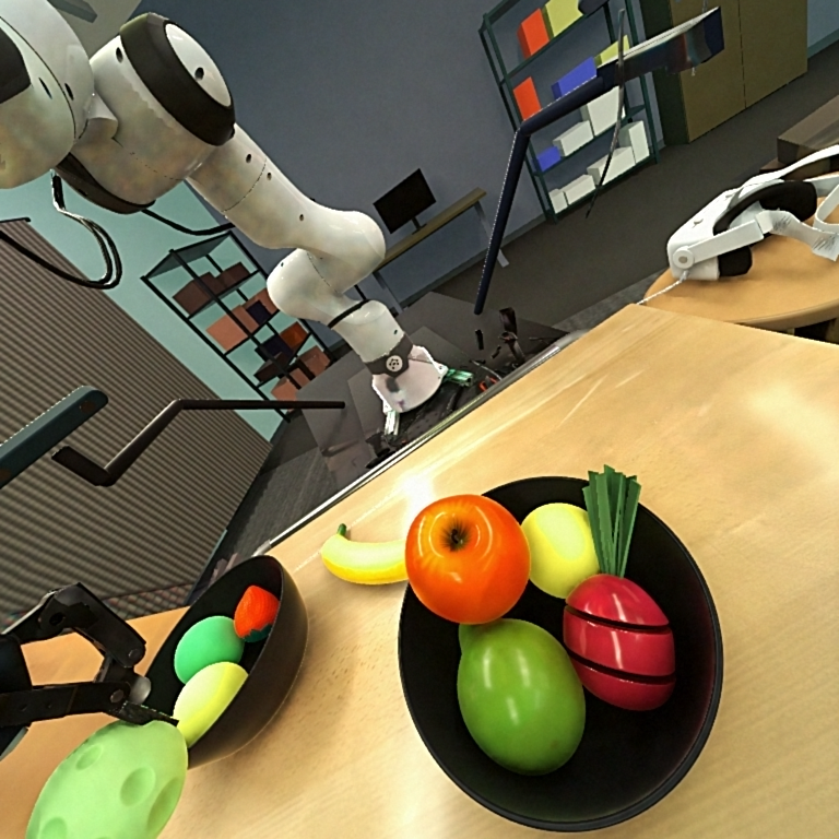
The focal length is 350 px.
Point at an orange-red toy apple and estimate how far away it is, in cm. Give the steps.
Position in the image: (459, 585)
Endpoints: (404, 559), (530, 559)
Span in pixels = 530 − 404 = 126 px
Actual span ≈ 7.3 cm
Distance from the camera = focal length × actual span / span in pixels = 350 × 7.3 / 126 = 20.3 cm
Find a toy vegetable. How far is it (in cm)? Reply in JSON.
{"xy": [616, 501], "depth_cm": 19.8}
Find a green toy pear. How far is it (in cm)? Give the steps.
Position in the image: (524, 717)
Endpoints: (458, 696), (584, 696)
Span in pixels = 584 − 458 = 126 px
Actual span ≈ 6.3 cm
Distance from the camera = focal length × actual span / span in pixels = 350 × 6.3 / 126 = 17.5 cm
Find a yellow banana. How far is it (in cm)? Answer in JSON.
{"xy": [386, 568], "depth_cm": 31.7}
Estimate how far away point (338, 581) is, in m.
0.382
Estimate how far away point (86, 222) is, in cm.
31.9
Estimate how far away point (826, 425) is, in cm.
23.6
